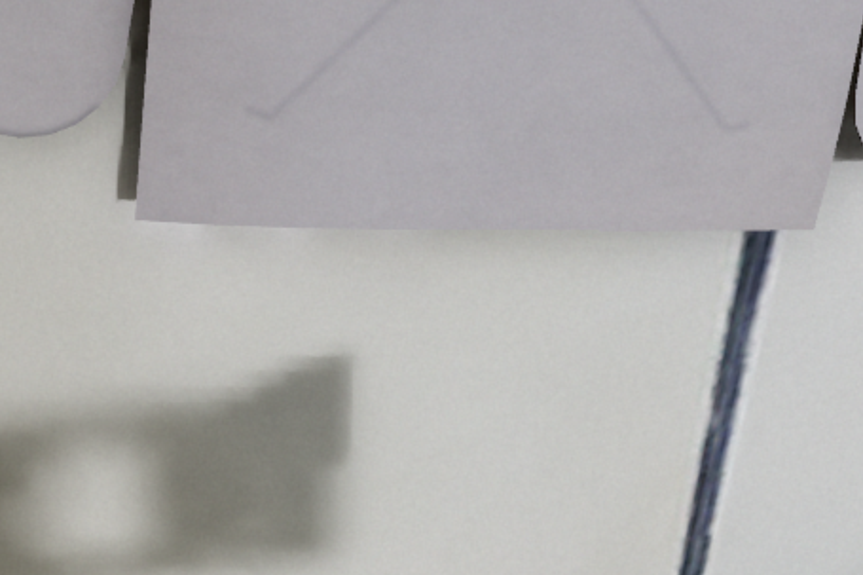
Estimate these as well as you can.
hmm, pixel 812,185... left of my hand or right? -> Right.
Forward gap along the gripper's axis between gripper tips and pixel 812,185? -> 43mm.
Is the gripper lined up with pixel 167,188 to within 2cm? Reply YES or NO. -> NO.
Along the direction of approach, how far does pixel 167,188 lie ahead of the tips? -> 35mm.
